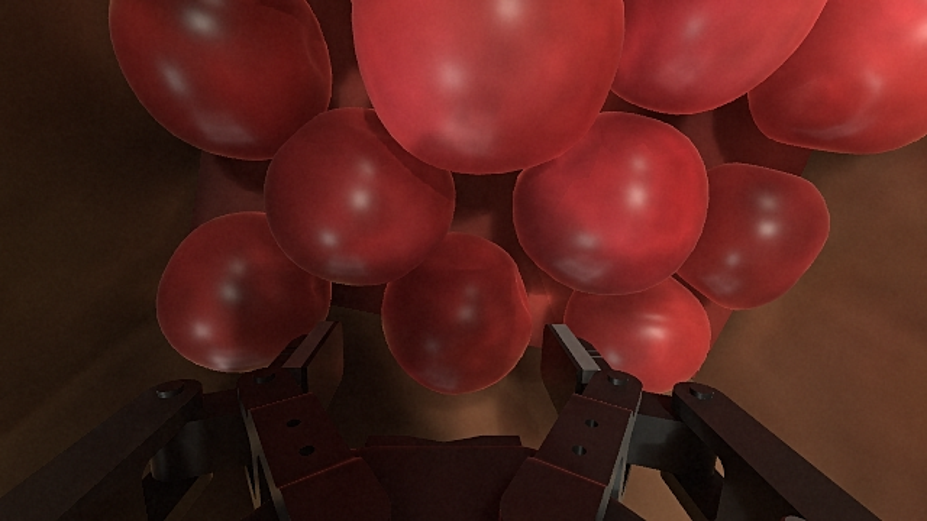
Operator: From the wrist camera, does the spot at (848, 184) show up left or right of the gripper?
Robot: right
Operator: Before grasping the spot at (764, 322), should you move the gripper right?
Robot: yes
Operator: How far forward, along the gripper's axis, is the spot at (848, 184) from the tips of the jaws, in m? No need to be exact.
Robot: 0.03 metres
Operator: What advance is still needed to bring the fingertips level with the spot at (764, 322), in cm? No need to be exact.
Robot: 4 centimetres
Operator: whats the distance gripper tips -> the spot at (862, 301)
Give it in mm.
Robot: 162 millimetres
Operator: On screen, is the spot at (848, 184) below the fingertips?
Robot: no
